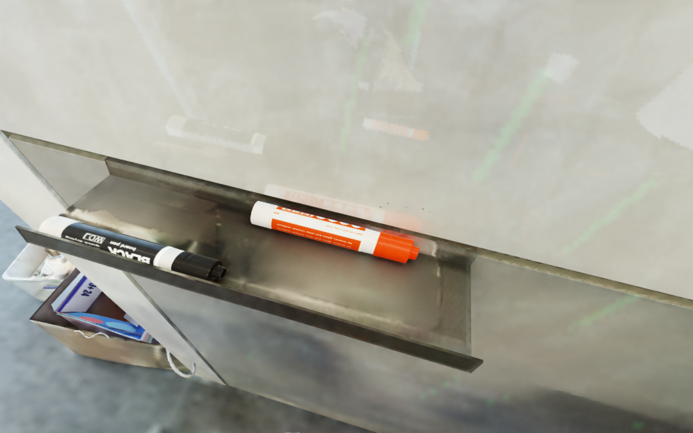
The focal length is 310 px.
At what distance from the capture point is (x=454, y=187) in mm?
181

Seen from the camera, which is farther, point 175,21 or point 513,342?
point 513,342

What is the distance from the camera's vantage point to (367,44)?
136 mm

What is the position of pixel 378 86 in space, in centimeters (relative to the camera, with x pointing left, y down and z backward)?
(-1.5, -6.3, -14.9)

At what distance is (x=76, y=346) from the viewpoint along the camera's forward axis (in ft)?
2.933

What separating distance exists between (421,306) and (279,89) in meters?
0.156

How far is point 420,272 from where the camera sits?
21.7cm

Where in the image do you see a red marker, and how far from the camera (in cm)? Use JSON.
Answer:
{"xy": [324, 232], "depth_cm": 21.7}

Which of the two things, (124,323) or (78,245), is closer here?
(78,245)

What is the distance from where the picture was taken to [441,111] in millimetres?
150

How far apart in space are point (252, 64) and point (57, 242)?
0.564 feet

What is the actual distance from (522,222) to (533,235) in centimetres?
1.4

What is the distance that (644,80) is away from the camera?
0.396 ft

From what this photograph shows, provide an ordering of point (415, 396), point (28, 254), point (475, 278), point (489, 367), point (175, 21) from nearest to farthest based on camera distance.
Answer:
1. point (175, 21)
2. point (475, 278)
3. point (489, 367)
4. point (415, 396)
5. point (28, 254)

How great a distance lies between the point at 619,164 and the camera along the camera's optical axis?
0.147 meters

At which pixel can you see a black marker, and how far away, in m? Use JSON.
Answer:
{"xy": [130, 245], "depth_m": 0.193}

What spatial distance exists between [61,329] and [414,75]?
3.522 ft

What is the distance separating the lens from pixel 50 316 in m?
0.839

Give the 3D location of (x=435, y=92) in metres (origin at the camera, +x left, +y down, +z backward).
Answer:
(-0.042, -0.058, -0.144)
